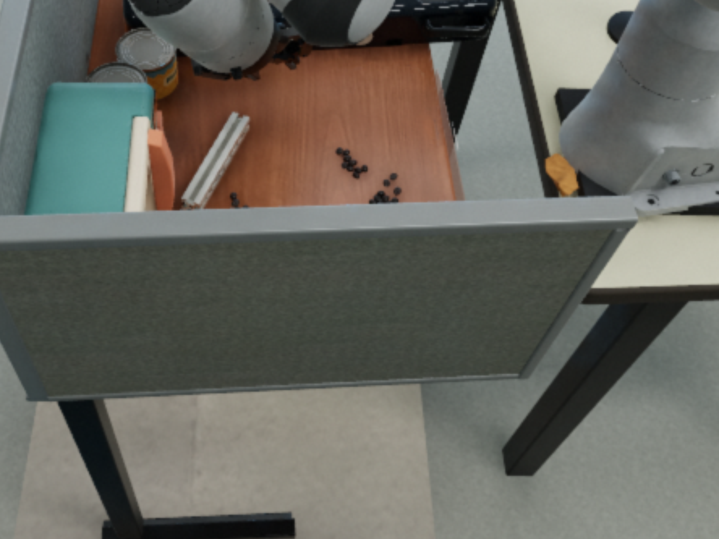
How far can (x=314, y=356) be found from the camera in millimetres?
804

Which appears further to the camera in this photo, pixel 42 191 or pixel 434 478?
pixel 434 478

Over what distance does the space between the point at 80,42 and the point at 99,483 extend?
581mm

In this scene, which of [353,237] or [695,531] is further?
[695,531]

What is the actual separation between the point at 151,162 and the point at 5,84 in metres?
0.157

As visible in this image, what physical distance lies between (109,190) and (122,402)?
2.926 ft

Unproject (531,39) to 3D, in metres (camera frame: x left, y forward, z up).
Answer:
(-0.219, 1.093, 0.294)

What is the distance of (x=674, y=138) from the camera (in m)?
0.887

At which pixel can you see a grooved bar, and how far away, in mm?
(211, 170), 904 mm

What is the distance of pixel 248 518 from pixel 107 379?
27.79 inches

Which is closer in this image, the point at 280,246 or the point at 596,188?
the point at 280,246

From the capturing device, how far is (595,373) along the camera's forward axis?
1.183m

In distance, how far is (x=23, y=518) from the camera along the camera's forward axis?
4.603 feet

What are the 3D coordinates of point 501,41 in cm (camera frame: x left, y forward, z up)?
(-35.2, 213.4, 57.2)

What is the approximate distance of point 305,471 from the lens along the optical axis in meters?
1.507

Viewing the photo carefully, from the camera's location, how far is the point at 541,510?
152.9 centimetres

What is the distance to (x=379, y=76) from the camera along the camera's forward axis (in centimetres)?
103.3

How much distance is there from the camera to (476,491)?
1.532m
